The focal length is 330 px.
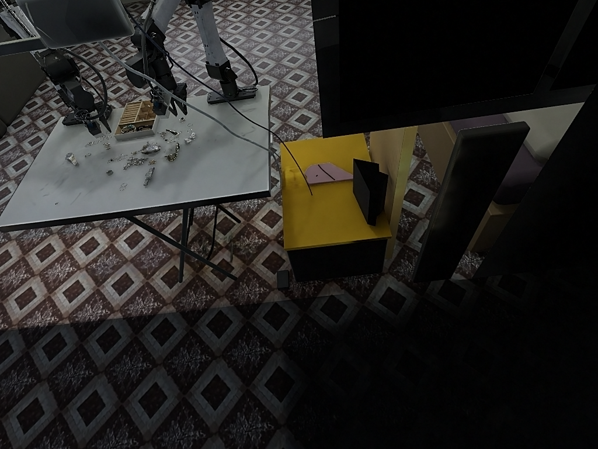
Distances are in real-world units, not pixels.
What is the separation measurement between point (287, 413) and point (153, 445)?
0.543m

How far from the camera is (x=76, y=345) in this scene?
1.590 m

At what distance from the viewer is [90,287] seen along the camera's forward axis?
5.834ft

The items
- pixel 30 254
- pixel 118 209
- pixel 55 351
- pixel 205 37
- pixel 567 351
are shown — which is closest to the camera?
pixel 118 209

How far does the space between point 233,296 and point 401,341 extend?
81.6 centimetres

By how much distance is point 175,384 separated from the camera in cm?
142.8

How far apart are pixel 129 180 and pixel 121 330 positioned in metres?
0.875

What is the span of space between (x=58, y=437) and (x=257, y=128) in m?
1.501

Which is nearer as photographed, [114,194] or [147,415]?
[114,194]

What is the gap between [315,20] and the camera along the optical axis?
62.2 cm

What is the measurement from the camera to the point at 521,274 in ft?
5.004

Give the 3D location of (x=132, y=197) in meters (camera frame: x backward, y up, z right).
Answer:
(-1.069, 0.086, -0.540)

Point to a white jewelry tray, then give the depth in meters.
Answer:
[134, 109], 1.351 meters

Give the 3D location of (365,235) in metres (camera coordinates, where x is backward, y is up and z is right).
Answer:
(-1.352, -0.047, 0.273)

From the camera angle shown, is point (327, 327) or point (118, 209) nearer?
point (118, 209)

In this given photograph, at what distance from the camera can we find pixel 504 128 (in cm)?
87.2

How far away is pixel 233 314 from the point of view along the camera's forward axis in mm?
1584

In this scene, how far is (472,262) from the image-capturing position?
1.589 meters
